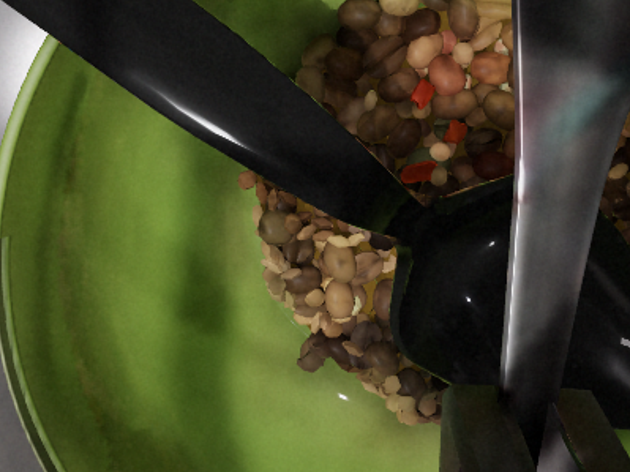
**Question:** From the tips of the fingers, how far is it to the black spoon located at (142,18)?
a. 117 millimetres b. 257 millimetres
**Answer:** a

